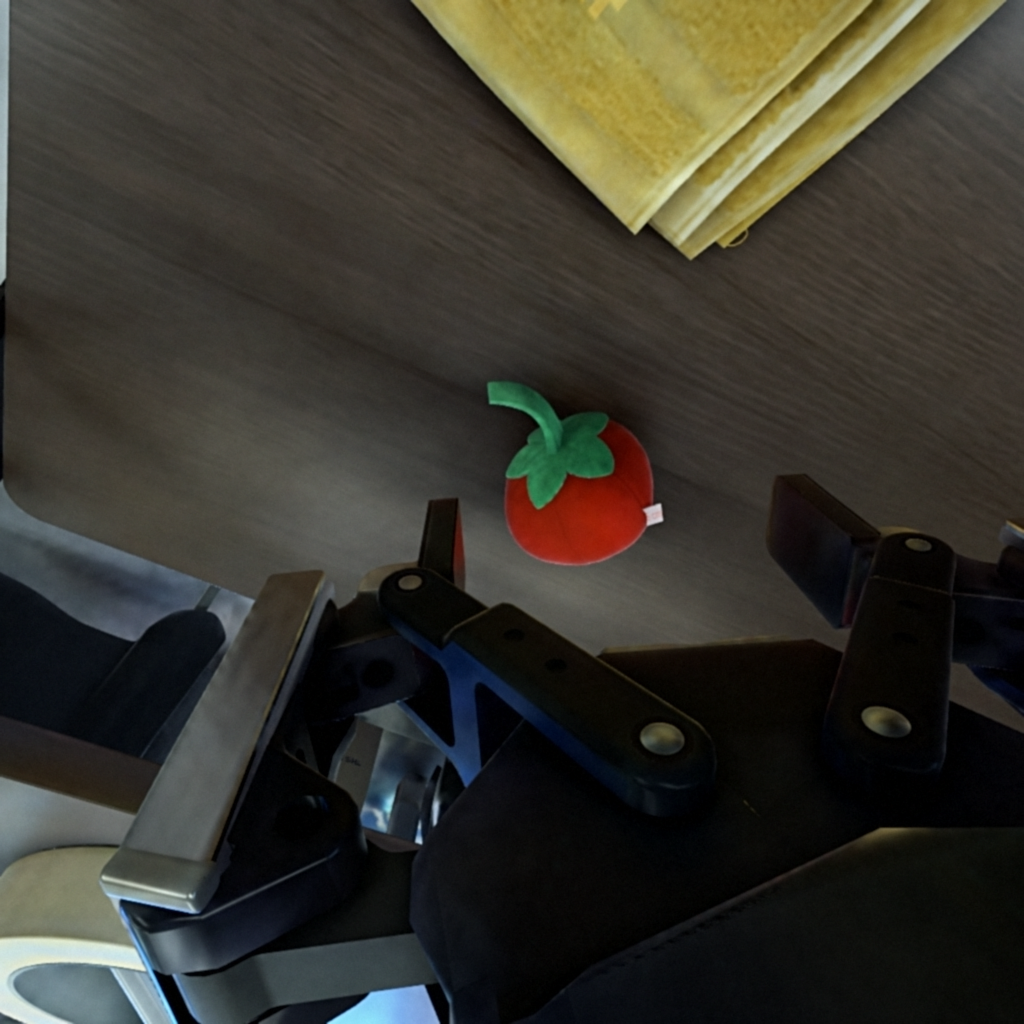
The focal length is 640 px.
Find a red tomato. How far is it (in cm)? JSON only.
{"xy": [601, 483], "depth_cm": 20.5}
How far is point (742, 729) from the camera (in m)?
0.082
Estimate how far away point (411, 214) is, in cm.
20.3
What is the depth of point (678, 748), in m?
0.071
